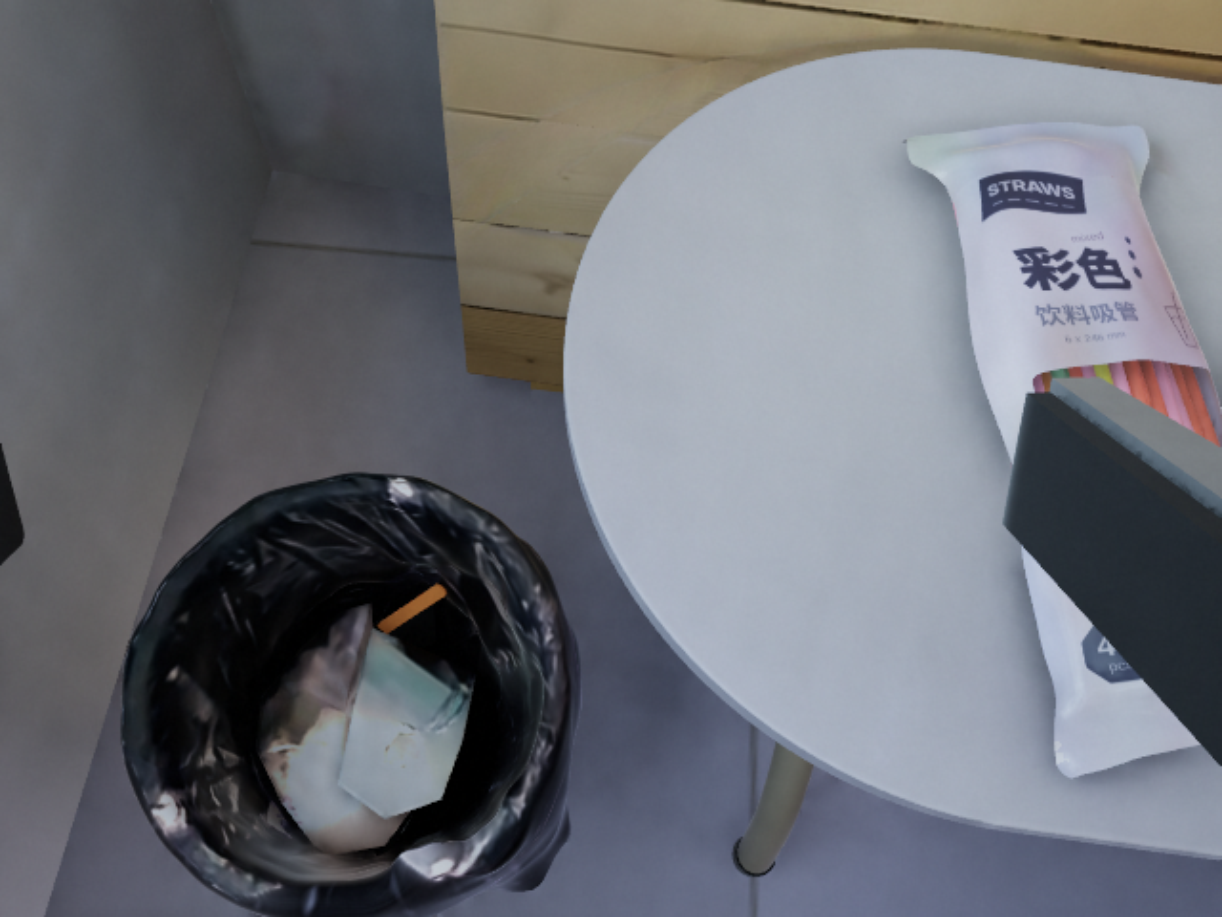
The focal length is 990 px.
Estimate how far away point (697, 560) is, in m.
0.403
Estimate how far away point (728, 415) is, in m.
0.432
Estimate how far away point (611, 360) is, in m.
0.440
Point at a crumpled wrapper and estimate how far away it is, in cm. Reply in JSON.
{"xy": [323, 753], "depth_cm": 62.2}
